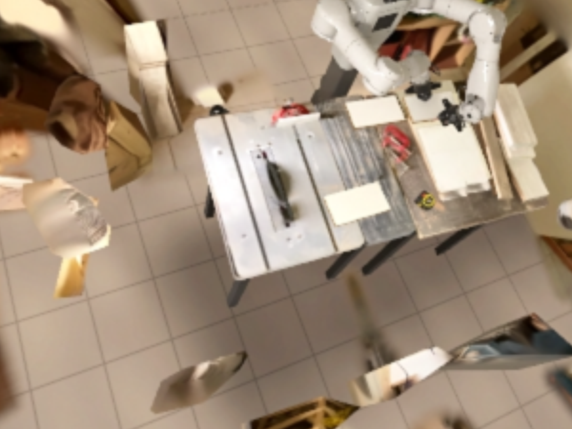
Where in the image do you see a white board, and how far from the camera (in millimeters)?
(357, 201), 2160 millimeters

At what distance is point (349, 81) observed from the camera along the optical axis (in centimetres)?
241.9

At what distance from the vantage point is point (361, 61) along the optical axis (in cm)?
187.1

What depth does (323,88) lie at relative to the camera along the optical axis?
8.295 feet

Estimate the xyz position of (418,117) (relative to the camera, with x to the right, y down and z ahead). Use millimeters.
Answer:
(554, -405, 2331)

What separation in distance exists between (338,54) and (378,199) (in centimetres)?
60.7

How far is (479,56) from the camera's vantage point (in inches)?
77.51

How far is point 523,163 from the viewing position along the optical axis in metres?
2.350

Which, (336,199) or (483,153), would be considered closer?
(336,199)

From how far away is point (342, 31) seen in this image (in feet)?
6.191

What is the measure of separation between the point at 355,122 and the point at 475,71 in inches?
20.43

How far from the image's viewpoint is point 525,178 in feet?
7.616

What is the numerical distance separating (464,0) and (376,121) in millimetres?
589

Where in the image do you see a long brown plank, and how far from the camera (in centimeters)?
[490,142], 235.0 centimeters

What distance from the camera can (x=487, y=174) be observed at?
7.580 ft

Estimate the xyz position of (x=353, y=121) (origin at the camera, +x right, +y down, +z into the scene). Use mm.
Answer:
(277, -381, 2295)

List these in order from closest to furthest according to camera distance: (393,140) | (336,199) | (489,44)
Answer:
(489,44)
(336,199)
(393,140)

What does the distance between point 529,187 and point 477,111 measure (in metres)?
0.481

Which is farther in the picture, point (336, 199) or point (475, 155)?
point (475, 155)
